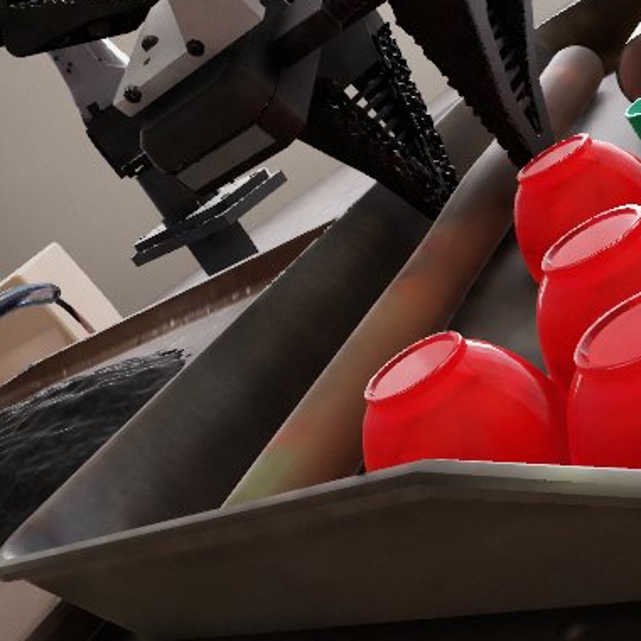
Depth of the spot at pixel column 447, row 64 from the viewer? Round it.
=> 10 inches.
Of the spot at pixel column 215, row 452 and the spot at pixel column 569, row 577, is the latter farther from the camera? Write 1 for yes and 0 for no.
=> 0
Need depth of the spot at pixel column 562, row 589 from the camera. Round it.
=> 5 inches.
is the spot at pixel column 387, row 73 nearer to camera compared to the spot at pixel column 323, row 635
Write 1 for yes and 0 for no.
=> 0
distance camera the spot at pixel column 31, row 53
Round it.
=> 16 inches.
How distant is the spot at pixel column 215, row 452 from the spot at pixel column 323, row 635? Round it.
=> 3 inches.
Based on this photo, what's the distance between the spot at pixel column 447, row 64 and the spot at pixel column 569, row 577? Round it.
=> 7 inches.
